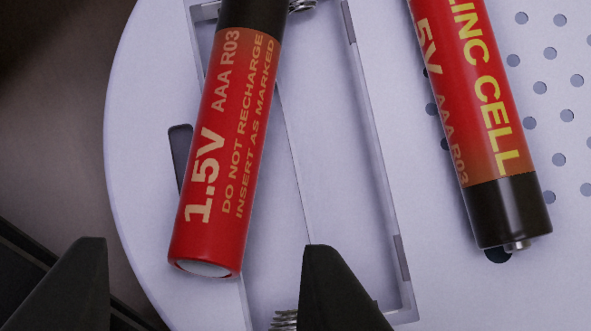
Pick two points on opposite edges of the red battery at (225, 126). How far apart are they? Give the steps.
Actual span ≈ 1.0 cm
Edges: (195, 121), (265, 134)
Span in the image = √((265 - 195)² + (134 - 121)²) = 71 px
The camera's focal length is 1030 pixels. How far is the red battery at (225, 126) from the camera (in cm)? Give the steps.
Depth = focal length · actual span / span in the image = 1030 · 1.0 / 71 = 14.5 cm
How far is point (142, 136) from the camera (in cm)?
15.1
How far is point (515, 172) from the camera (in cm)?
13.6
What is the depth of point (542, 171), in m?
0.146
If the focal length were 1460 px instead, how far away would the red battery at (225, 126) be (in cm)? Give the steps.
Depth = focal length · actual span / span in the image = 1460 · 1.0 / 71 = 20.6 cm
